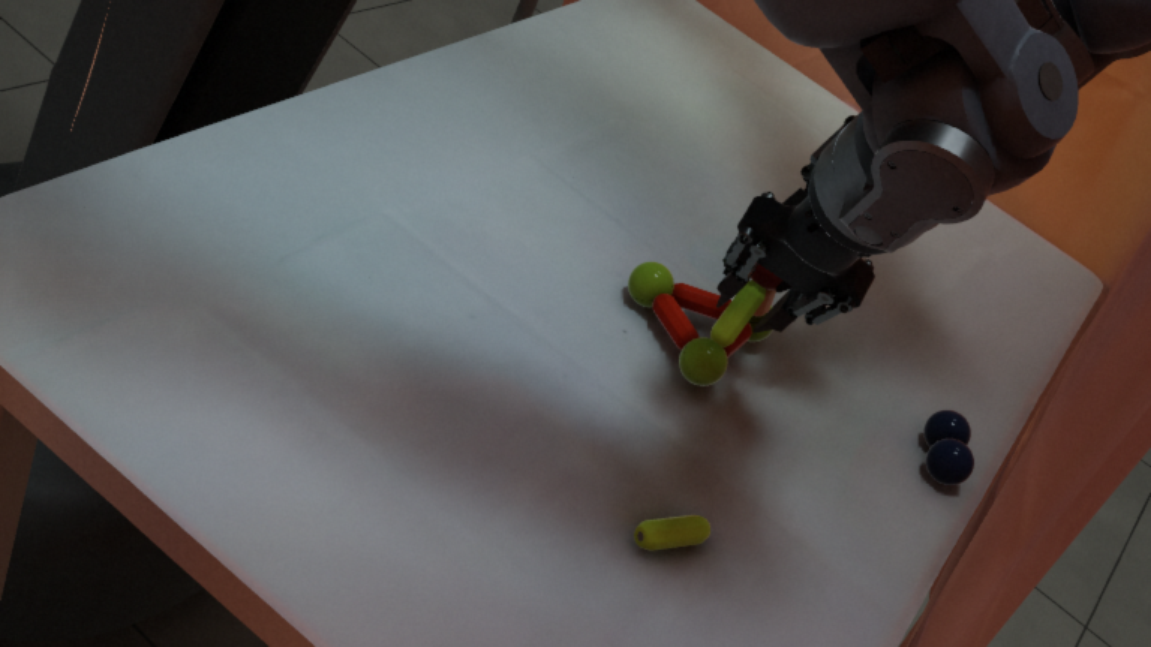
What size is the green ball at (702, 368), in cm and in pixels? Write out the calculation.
Real size ≈ 3.4 cm
Edges: (702, 337), (702, 386)
Apparent size = 386 − 337 = 49 px
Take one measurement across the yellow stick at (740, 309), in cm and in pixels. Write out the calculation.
Real size ≈ 5.1 cm
Edges: (717, 342), (759, 284)
Apparent size = √((759 − 717)² + (342 − 284)²) = 72 px
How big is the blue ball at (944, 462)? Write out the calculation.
Real size ≈ 3.4 cm
Edges: (926, 462), (973, 462)
Apparent size = 973 − 926 = 47 px
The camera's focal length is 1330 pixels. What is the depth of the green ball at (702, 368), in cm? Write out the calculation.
Distance = focal length × real size / apparent size = 1330 × 3.4 / 49 = 92.3 cm
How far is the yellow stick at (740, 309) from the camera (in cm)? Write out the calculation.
Distance = focal length × real size / apparent size = 1330 × 5.1 / 72 = 94.2 cm
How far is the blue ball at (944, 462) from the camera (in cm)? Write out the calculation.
Distance = focal length × real size / apparent size = 1330 × 3.4 / 47 = 96.2 cm
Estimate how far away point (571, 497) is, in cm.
82.1
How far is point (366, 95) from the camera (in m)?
1.074
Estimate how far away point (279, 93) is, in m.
1.253
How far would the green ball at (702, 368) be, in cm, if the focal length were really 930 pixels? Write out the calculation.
Distance = focal length × real size / apparent size = 930 × 3.4 / 49 = 64.5 cm
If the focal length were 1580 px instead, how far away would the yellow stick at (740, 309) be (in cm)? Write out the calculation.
Distance = focal length × real size / apparent size = 1580 × 5.1 / 72 = 111.9 cm
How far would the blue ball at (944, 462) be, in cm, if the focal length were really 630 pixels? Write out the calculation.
Distance = focal length × real size / apparent size = 630 × 3.4 / 47 = 45.6 cm
